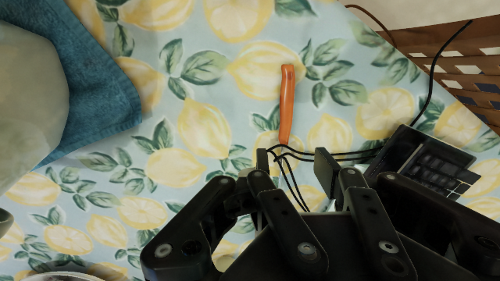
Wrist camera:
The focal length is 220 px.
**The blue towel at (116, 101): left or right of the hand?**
left

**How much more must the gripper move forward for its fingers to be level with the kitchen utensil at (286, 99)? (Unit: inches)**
4.6 in

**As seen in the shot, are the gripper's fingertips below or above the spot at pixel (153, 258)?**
above

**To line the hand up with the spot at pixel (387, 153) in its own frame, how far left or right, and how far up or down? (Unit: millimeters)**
146 mm to the right, then 43 mm down

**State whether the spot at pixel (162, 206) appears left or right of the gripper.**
left

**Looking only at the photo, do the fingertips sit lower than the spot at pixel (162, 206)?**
no

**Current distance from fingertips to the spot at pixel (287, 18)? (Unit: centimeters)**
16.3 cm

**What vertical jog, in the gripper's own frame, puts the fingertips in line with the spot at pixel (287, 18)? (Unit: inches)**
4.4 in up

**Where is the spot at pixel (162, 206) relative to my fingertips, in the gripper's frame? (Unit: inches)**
6.7 in to the left, then 6.0 in down, then 5.5 in forward

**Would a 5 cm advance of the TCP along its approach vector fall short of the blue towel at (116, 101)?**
yes

